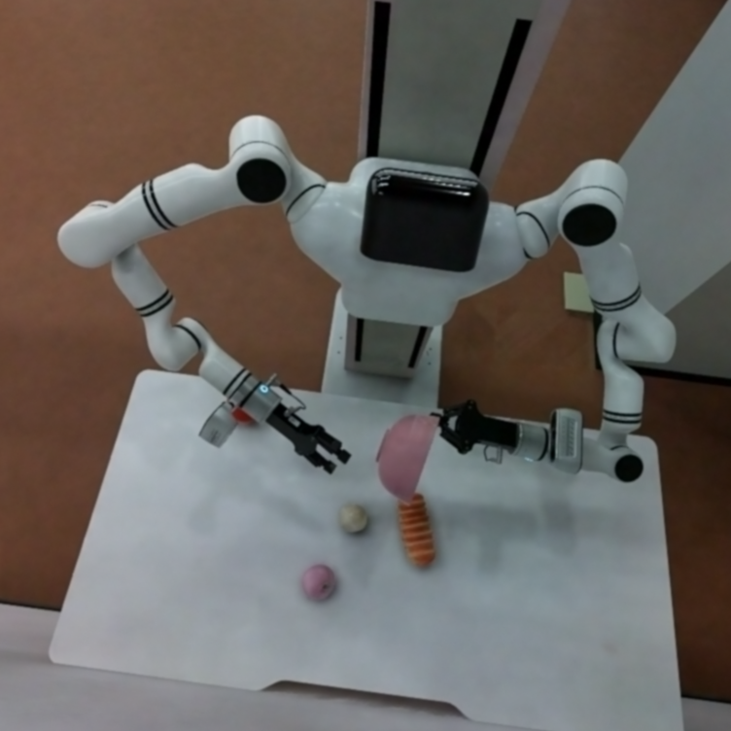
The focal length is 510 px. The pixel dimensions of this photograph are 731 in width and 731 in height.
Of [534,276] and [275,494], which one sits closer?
[275,494]

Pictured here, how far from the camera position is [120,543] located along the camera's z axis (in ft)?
3.426

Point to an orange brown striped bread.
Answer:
(417, 539)

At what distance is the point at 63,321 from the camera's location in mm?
2031

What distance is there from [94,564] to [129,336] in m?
1.178

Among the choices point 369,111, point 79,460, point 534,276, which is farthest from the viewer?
point 534,276

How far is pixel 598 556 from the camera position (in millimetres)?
1076

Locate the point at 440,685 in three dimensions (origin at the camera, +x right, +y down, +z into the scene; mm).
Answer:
(143, 606, 975)

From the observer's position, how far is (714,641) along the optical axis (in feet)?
5.572

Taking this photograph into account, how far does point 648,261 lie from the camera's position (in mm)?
1766

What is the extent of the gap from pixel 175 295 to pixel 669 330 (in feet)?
5.956

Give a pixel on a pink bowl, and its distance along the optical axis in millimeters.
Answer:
[408,442], 771 millimeters

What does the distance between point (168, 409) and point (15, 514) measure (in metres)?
1.041

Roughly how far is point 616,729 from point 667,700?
117mm

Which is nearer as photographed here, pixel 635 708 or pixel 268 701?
pixel 268 701

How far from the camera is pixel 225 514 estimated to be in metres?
1.074

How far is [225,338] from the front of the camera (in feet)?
6.670

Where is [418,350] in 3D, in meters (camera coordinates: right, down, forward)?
(0.152, -0.044, 1.466)

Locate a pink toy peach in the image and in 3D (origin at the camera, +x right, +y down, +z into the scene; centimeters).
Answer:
[313,579], at (-10.0, 41.1, 98.8)

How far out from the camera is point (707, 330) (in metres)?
1.684
